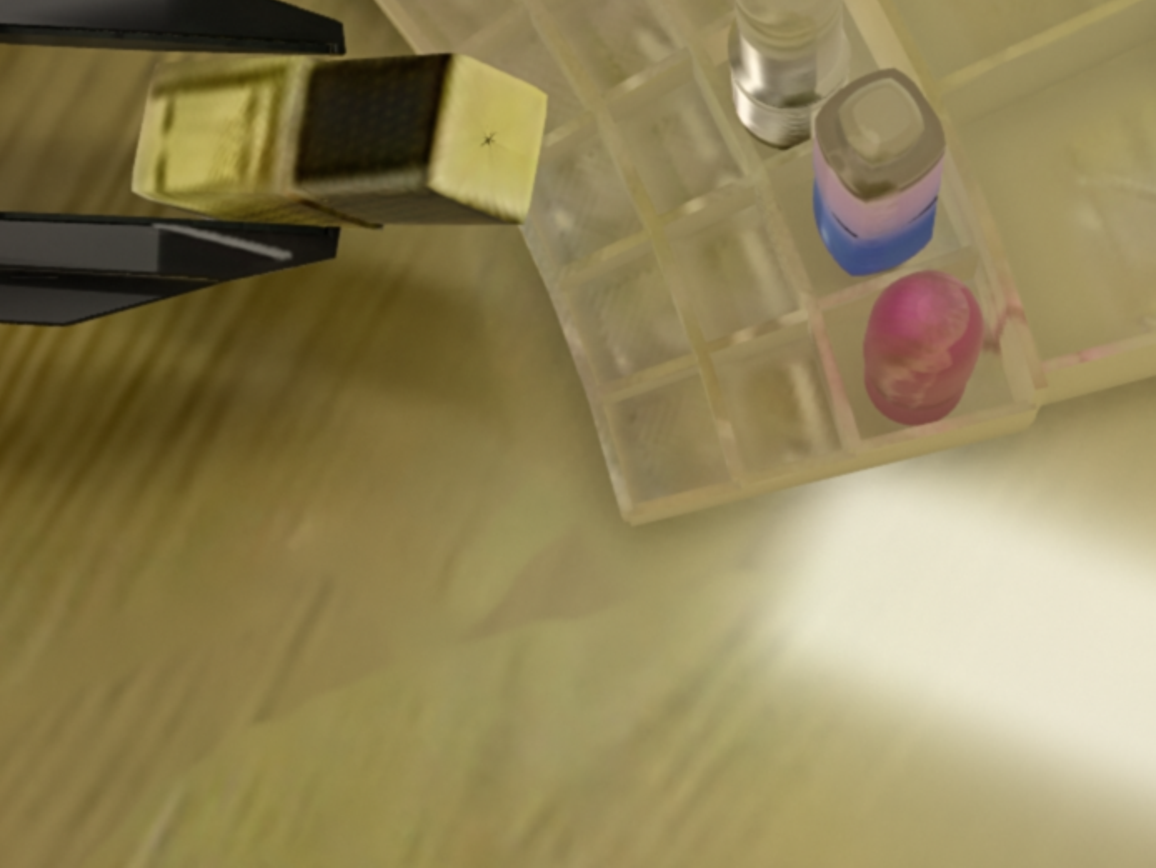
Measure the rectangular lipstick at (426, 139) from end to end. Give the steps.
Real span ≈ 3.4 cm
Edge pixels: (314, 119), (537, 159)
Apparent span = √((537 − 314)² + (159 − 119)²) = 227 px
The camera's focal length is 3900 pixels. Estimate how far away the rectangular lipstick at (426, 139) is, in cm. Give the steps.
Distance = focal length × real span ÷ apparent span = 3900 × 3.4 ÷ 227 = 58.4 cm
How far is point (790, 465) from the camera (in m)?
0.67
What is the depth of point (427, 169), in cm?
54.5
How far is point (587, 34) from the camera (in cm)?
70.0
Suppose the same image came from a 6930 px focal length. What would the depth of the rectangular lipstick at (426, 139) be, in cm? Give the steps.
Distance = focal length × real span ÷ apparent span = 6930 × 3.4 ÷ 227 = 103.8 cm
